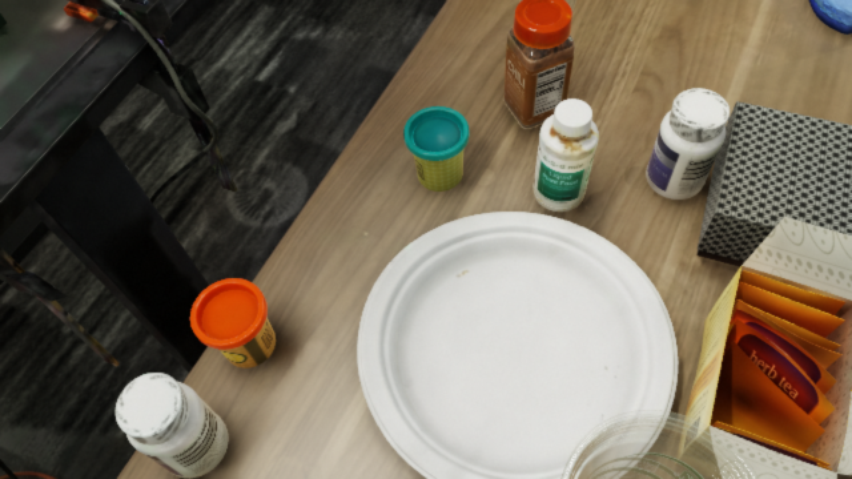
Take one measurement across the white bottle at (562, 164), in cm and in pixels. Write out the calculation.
Actual size ≈ 4.1 cm
Endpoints: (536, 160), (590, 169)
Size in pixels = √((590 - 536)² + (169 - 160)²) = 55 px
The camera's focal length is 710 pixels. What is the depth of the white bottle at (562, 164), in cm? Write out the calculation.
Distance from the camera = focal length · actual size / size in pixels = 710 · 4.1 / 55 = 52.9 cm
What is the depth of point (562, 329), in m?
0.512
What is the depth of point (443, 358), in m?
0.506
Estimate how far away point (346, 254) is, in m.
0.560
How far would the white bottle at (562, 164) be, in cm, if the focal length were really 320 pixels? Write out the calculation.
Distance from the camera = focal length · actual size / size in pixels = 320 · 4.1 / 55 = 23.9 cm
